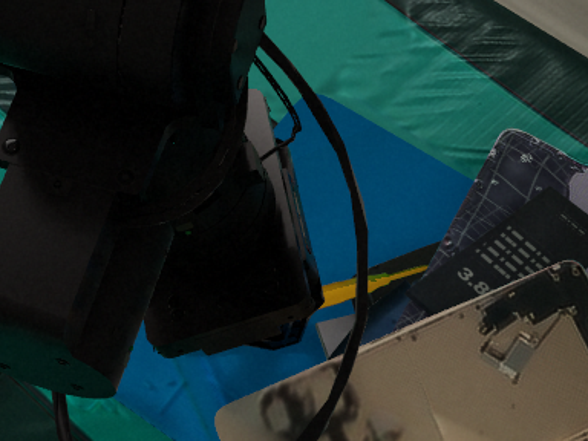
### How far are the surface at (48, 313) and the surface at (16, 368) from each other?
~5.8 centimeters

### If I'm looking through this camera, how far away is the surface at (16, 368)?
Around 50.1 centimeters.

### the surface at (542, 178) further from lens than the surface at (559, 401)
yes

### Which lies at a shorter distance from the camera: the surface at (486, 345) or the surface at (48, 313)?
Should be the surface at (48, 313).

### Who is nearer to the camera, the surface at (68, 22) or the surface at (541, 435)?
Looks like the surface at (68, 22).

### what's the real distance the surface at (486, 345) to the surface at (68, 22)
Estimated: 26.4 centimeters.

